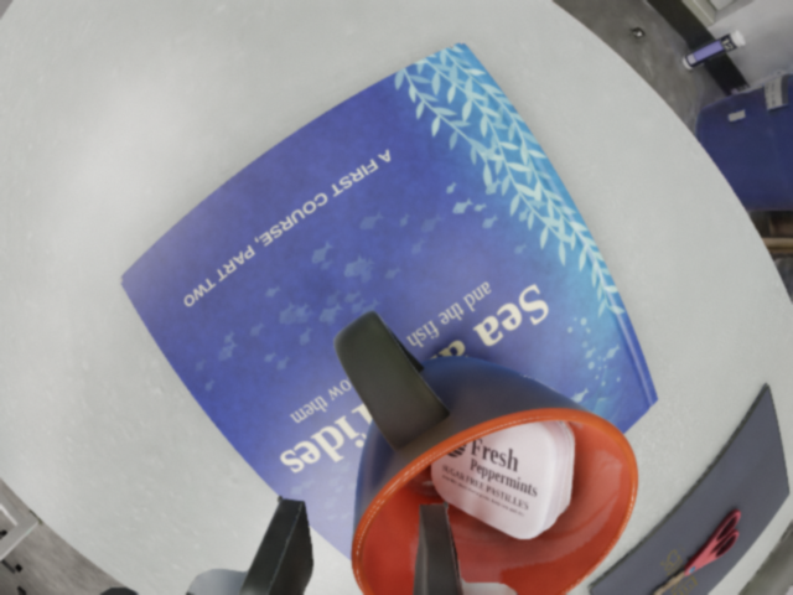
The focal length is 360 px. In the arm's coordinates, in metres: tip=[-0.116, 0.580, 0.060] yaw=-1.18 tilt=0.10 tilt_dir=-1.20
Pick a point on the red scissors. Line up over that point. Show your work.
Red scissors: pixel (706, 549)
Spot straight below the gripper: (361, 457)
Offset right in the picture ≈ 0.368 m
Offset up in the picture ≈ -0.233 m
Picture right, in the arm's axes = (cos(yaw), sin(yaw)) = (cos(-1.18), sin(-1.18)) = (0.381, -0.925)
Picture up, in the arm's axes = (-sin(yaw), cos(yaw)) = (0.925, 0.381)
Move = offset right × picture right + offset up × picture up = 0.368 × (0.381, -0.925) + (-0.233) × (0.925, 0.381) = (-0.075, -0.429) m
New position = tip + move = (-0.116, 0.580) + (-0.075, -0.429) = (-0.191, 0.151) m
Length of the move = √((-0.075)² + (-0.429)²) = 0.436 m
Lined up to begin with (within 0.02 m)? 0.436 ≥ 0.02, so no
